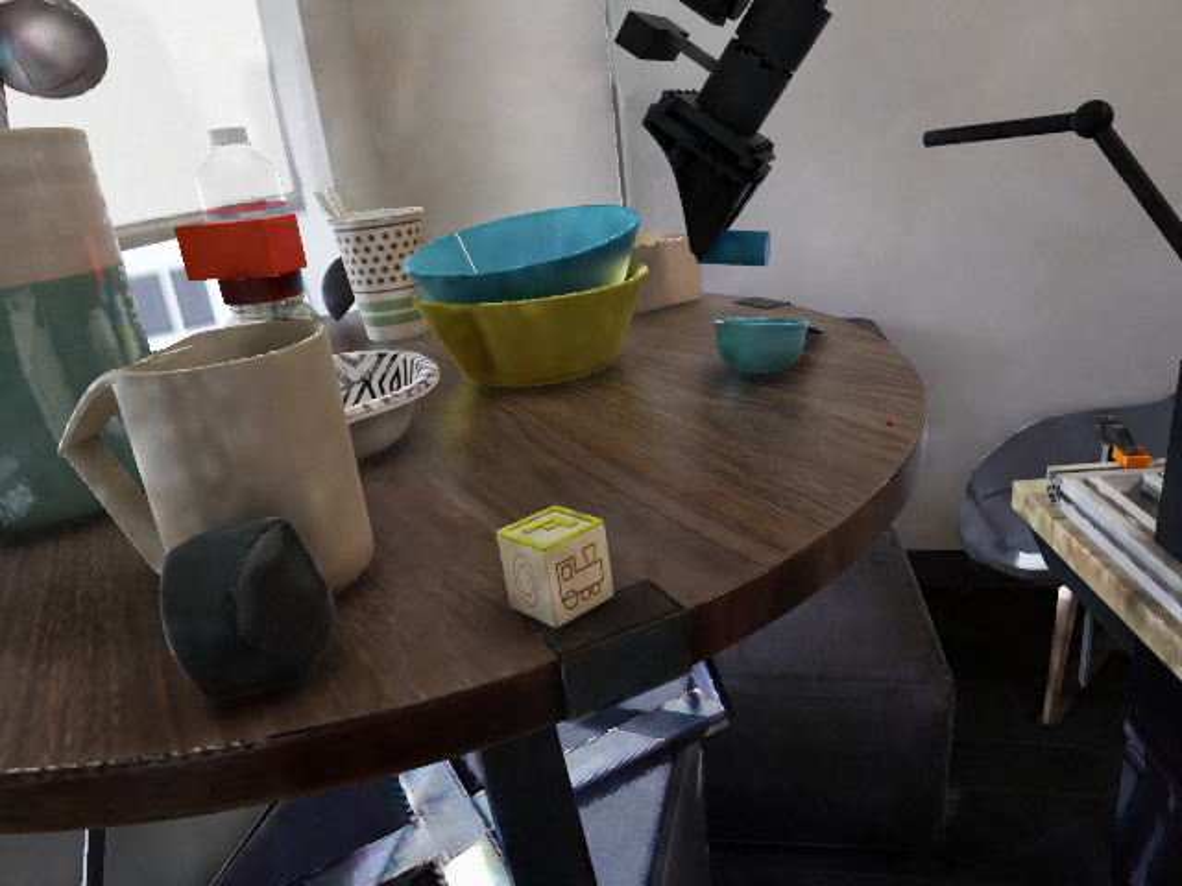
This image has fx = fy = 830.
The distance from the camera to the yellow green bowl near (571,333) is 55 centimeters.
The estimate for the length of the red block near (261,246) is 7 centimeters.
Measured from the camera, the farther of the teal scooper near (754,351) and the beige mug near (207,431) is the teal scooper.
From the lens, the red block near (261,246) is about 43 centimeters away.
The estimated distance from the beige mug near (207,431) to the teal scooper near (754,351) is 34 centimeters.
